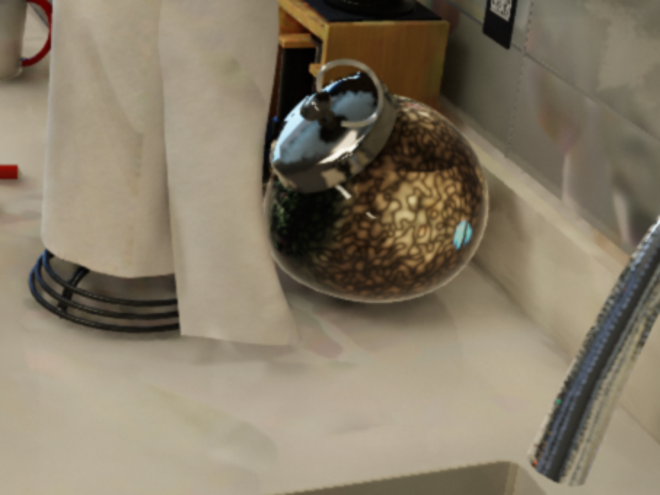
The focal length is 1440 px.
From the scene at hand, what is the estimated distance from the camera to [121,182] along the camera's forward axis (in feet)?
3.557

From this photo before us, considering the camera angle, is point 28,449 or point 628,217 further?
point 628,217

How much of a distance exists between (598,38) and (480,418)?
0.318 metres

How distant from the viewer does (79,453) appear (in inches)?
38.58

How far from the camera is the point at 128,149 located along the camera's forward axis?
42.23 inches

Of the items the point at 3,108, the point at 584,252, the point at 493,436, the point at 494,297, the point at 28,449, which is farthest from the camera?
the point at 3,108

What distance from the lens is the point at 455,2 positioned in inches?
53.42

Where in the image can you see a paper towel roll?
(162, 107)

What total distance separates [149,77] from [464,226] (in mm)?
287

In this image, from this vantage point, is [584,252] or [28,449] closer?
[28,449]

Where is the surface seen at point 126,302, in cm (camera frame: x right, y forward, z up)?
(-15.9, 111.9, -4.2)

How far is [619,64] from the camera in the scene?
3.660ft

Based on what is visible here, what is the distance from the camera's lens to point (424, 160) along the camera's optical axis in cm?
115.1

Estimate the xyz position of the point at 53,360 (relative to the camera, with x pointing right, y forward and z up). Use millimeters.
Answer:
(-209, 1085, -85)

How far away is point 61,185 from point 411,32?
37.3cm

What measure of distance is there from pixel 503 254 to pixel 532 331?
3.42 inches

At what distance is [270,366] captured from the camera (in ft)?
3.644

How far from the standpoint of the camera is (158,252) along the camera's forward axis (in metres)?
1.115
